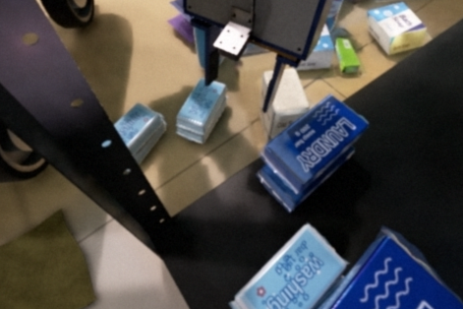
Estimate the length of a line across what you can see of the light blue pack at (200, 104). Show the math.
True size ≈ 5.5 cm
Opposite edges: (187, 98), (216, 113)
Apparent size = √((216 − 187)² + (113 − 98)²) = 33 px
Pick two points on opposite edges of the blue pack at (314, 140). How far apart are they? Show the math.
True size ≈ 6.4 cm
Opposite edges: (296, 120), (334, 161)
Apparent size = √((334 − 296)² + (161 − 120)²) = 56 px
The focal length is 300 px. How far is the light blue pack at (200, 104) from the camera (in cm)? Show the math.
Depth = focal length × true size / apparent size = 300 × 5.5 / 33 = 50.0 cm
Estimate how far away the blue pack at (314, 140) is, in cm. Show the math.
Depth = focal length × true size / apparent size = 300 × 6.4 / 56 = 34.3 cm
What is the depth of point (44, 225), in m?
0.45
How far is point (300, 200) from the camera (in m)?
0.37
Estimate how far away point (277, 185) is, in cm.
37.9
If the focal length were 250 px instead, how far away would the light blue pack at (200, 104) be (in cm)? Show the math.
Depth = focal length × true size / apparent size = 250 × 5.5 / 33 = 41.7 cm
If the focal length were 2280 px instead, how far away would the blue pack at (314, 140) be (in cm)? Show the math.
Depth = focal length × true size / apparent size = 2280 × 6.4 / 56 = 260.6 cm
